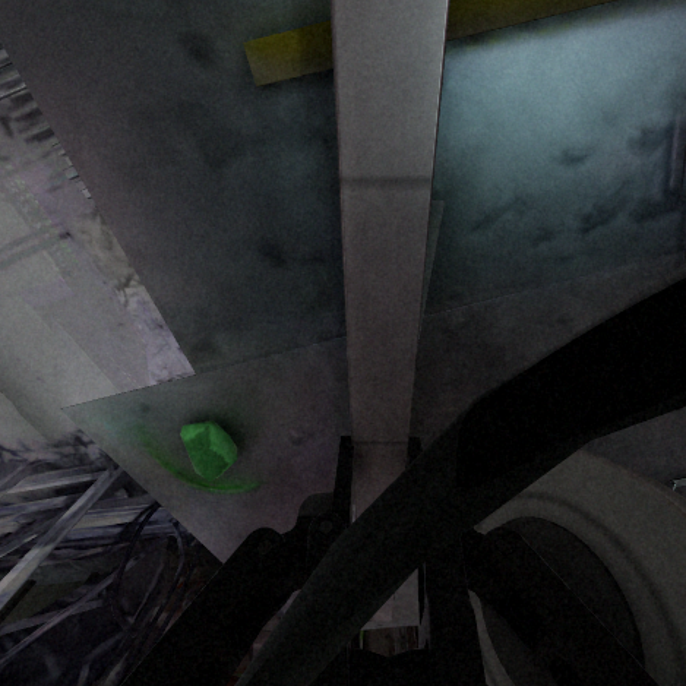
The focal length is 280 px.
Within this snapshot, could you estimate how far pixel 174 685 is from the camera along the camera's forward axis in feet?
0.211

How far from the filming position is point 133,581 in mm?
1386

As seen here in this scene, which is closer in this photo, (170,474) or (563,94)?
(563,94)

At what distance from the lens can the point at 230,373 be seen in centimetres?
15.1

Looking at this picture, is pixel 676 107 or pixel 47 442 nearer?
pixel 676 107

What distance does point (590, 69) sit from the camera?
0.281ft

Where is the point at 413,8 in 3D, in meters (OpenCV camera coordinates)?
(0.016, -0.071, 0.064)

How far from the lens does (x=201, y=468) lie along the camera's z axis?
0.165 m

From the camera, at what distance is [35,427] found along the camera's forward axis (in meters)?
1.440

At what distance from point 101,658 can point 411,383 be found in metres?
1.931

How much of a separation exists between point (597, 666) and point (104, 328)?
4.751ft

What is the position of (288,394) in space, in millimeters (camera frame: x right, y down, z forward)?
(-26, 29, 154)

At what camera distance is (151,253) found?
12.7 centimetres

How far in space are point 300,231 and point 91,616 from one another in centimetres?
185.2

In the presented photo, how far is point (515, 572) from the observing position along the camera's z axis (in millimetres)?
74

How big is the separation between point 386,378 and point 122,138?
0.124m

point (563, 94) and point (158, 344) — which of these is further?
point (158, 344)
